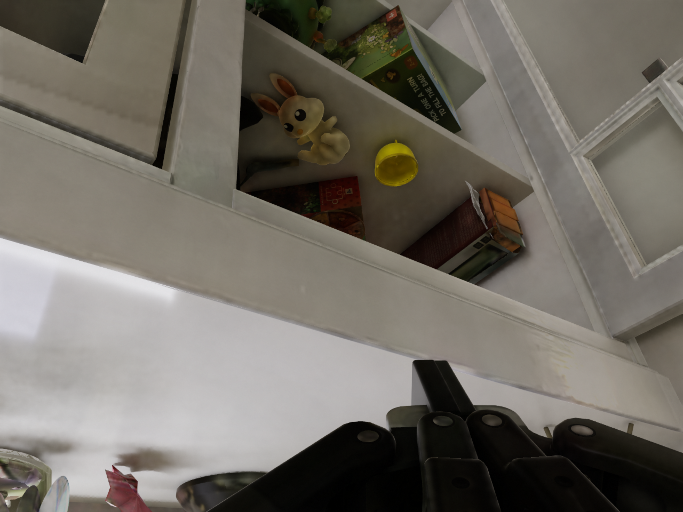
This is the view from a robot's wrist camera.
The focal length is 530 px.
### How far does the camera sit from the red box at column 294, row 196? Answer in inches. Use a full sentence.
Relative to the camera, the red box at column 294, row 196 sits at a depth of 29.1 inches.

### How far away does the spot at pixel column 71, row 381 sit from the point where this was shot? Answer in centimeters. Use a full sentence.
Relative to the camera, the spot at pixel column 71, row 381 sits at a depth of 33.2 centimeters.

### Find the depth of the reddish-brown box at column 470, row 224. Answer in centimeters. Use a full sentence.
Along the camera's viewing axis, the reddish-brown box at column 470, row 224 is 77.7 centimeters out.

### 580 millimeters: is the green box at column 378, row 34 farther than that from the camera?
yes

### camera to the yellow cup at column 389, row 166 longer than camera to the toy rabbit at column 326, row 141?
yes

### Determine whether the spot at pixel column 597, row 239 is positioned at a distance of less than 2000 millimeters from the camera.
yes

